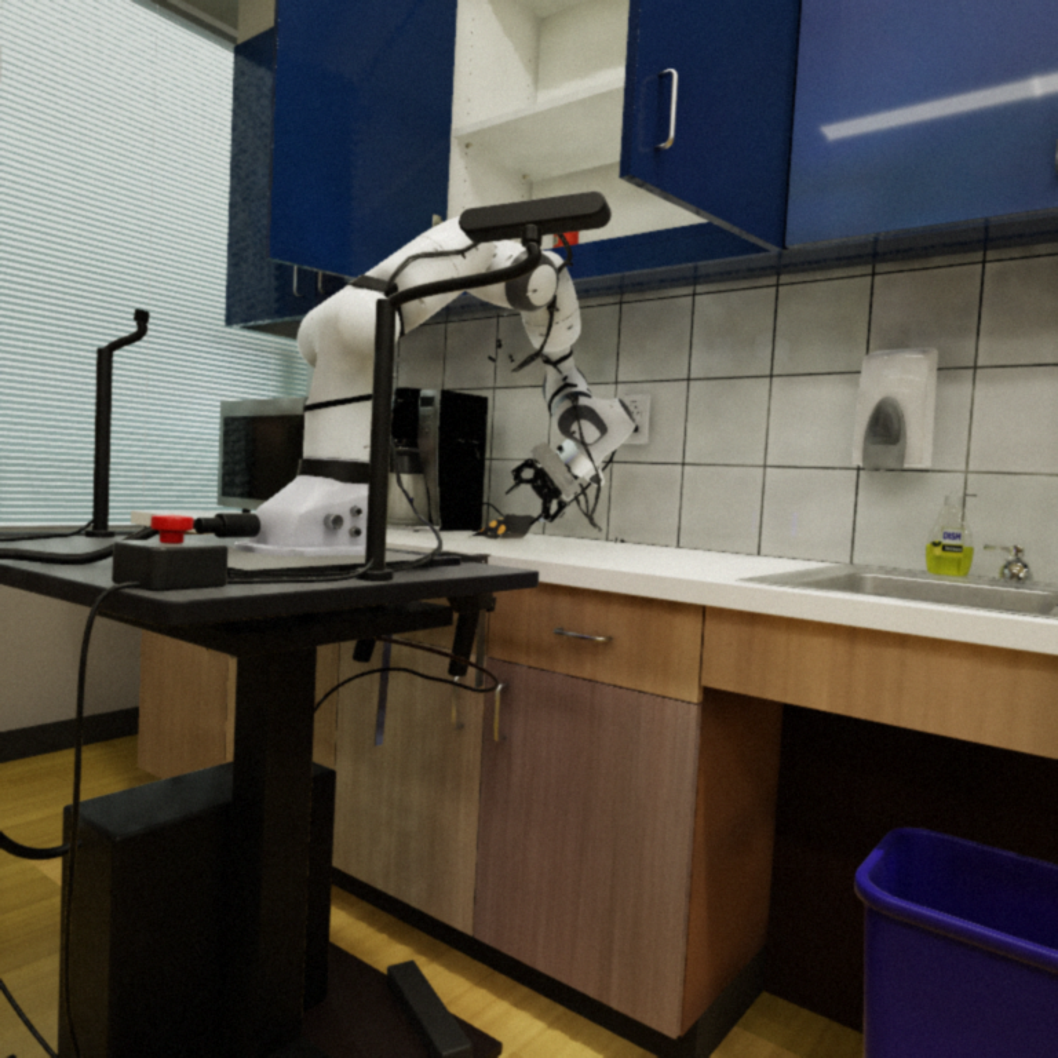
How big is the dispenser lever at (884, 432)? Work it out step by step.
Physical span ≈ 14.7 cm
Endpoints: (884, 396), (884, 472)
Apparent span = 472 - 396 = 76 px
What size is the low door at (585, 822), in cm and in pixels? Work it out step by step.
Physical span ≈ 54.8 cm
Endpoints: (574, 988), (595, 680)
Apparent span = sqrt((595 - 574)^2 + (988 - 680)^2) = 309 px
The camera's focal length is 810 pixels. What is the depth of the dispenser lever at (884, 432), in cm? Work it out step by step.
Depth = focal length * physical span / apparent span = 810 * 14.7 / 76 = 156.7 cm
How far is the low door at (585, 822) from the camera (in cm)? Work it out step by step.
Depth = focal length * physical span / apparent span = 810 * 54.8 / 309 = 143.7 cm
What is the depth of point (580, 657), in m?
1.399
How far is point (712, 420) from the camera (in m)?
1.885
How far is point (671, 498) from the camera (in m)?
1.952
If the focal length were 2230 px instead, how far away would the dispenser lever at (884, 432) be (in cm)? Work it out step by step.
Depth = focal length * physical span / apparent span = 2230 * 14.7 / 76 = 431.3 cm
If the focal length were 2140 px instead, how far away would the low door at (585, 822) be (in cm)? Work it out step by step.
Depth = focal length * physical span / apparent span = 2140 * 54.8 / 309 = 379.5 cm
